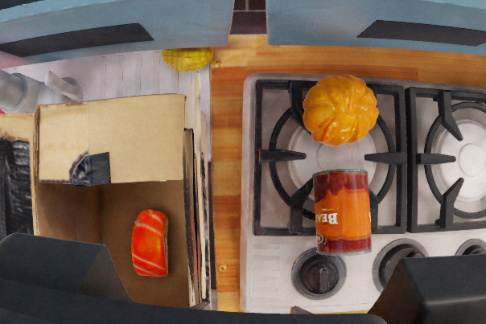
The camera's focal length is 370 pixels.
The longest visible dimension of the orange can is 0.06 metres.
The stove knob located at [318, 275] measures 0.04 metres across.
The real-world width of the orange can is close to 0.04 metres.
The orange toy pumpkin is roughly 0.06 metres across.
